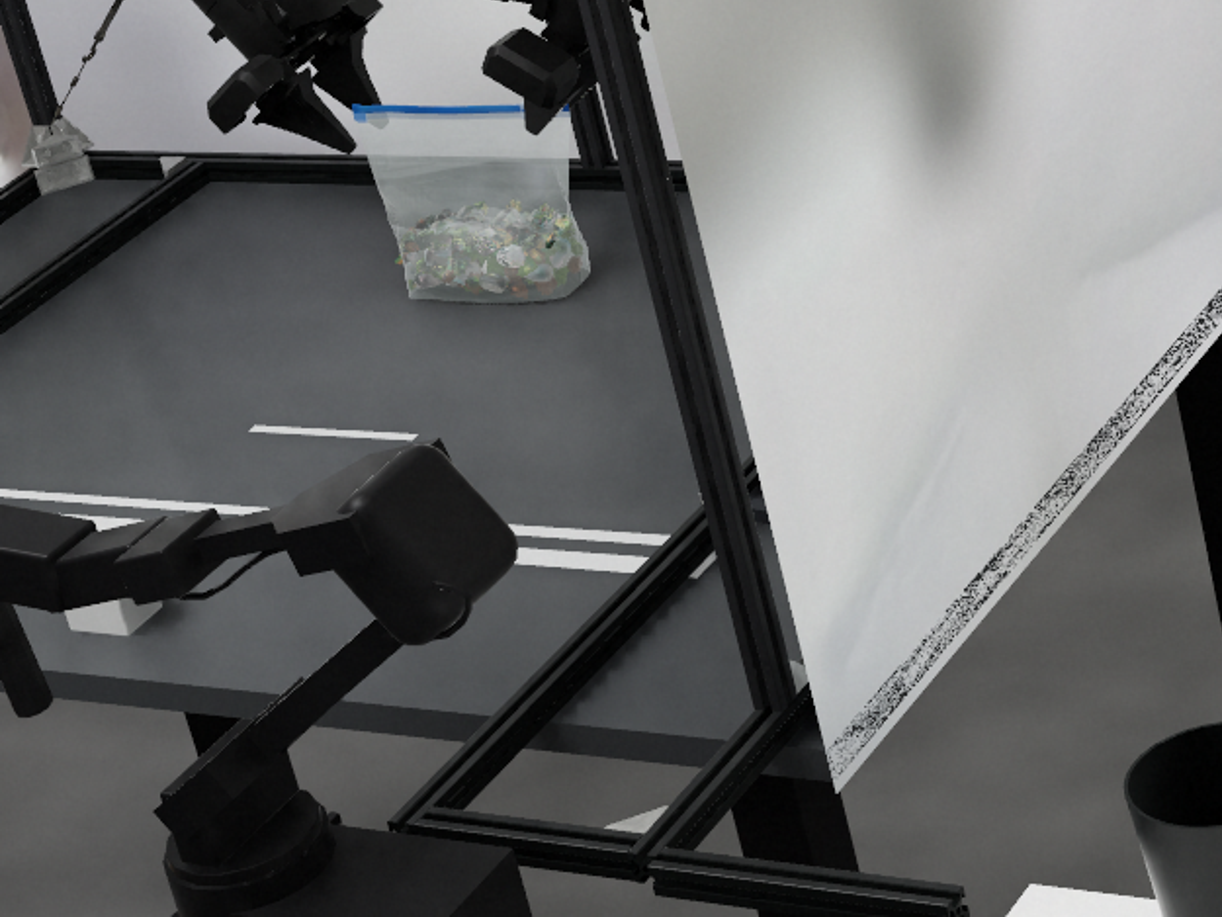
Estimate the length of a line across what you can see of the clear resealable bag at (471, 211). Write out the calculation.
Actual span ≈ 15.6 cm
Edges: (470, 105), (472, 302)
Span in pixels = √((472 - 470)² + (302 - 105)²) = 197 px
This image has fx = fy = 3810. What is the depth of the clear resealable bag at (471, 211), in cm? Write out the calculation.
Depth = focal length × actual span / span in pixels = 3810 × 15.6 / 197 = 301.7 cm
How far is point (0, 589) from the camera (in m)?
2.119
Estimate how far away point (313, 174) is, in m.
3.277
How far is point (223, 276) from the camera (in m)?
3.128
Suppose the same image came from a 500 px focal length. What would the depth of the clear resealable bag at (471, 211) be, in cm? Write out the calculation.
Depth = focal length × actual span / span in pixels = 500 × 15.6 / 197 = 39.6 cm
